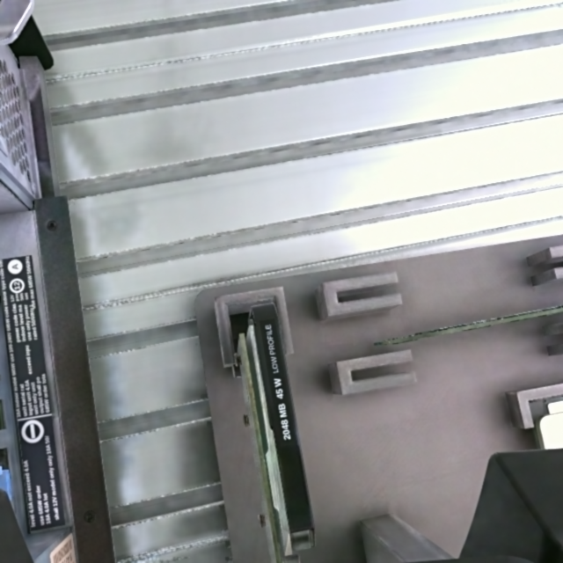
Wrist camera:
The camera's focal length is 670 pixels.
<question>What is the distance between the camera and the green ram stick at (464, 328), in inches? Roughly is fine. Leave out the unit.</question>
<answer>12</answer>
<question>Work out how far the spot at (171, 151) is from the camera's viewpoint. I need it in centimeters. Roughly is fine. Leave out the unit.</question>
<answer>34</answer>
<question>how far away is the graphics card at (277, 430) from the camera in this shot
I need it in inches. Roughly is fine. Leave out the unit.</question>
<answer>9</answer>
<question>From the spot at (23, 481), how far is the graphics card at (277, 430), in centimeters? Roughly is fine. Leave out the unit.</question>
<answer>13</answer>
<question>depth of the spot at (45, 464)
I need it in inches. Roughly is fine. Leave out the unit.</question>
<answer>12</answer>
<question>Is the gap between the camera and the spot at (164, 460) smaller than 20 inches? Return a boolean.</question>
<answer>true</answer>
